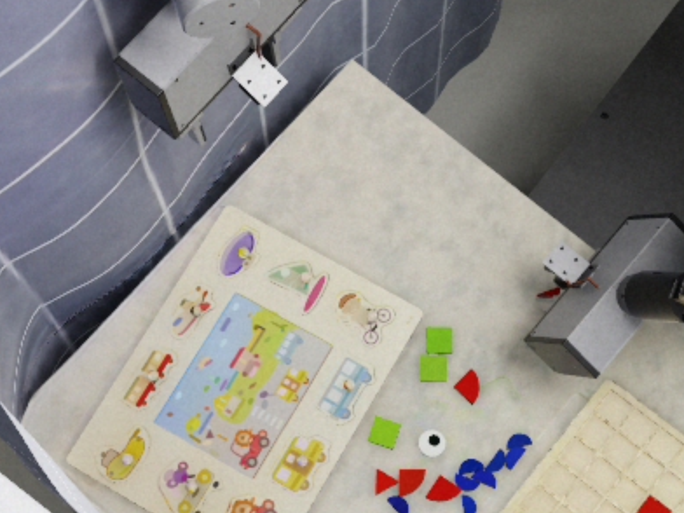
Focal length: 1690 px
measured depth of the wooden grid board at pixel (x=604, y=437):
158 cm
depth of the wooden vehicle puzzle board at pixel (x=238, y=381):
160 cm
point (x=313, y=480) depth estimate:
157 cm
estimated depth of point (x=243, y=510):
156 cm
